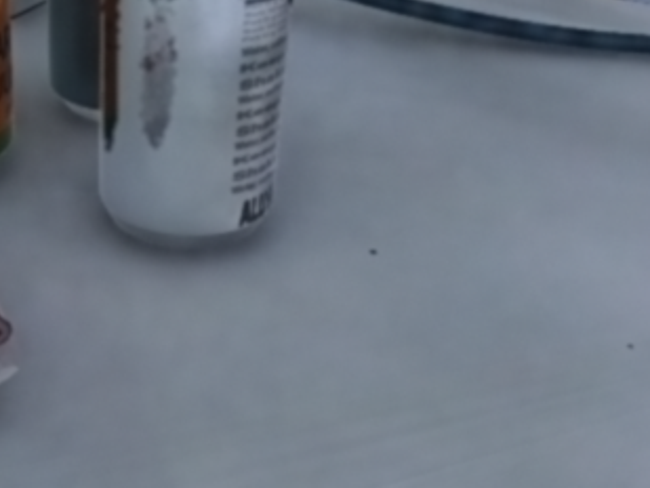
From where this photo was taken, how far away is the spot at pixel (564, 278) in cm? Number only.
35.7
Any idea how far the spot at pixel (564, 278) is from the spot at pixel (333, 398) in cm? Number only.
10.4
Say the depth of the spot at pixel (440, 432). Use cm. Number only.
28.2
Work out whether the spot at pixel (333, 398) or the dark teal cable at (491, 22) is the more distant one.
dark teal cable at (491, 22)
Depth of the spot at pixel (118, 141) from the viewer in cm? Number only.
33.2
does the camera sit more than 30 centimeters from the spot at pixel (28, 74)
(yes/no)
yes
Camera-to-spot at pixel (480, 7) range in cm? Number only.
60.3
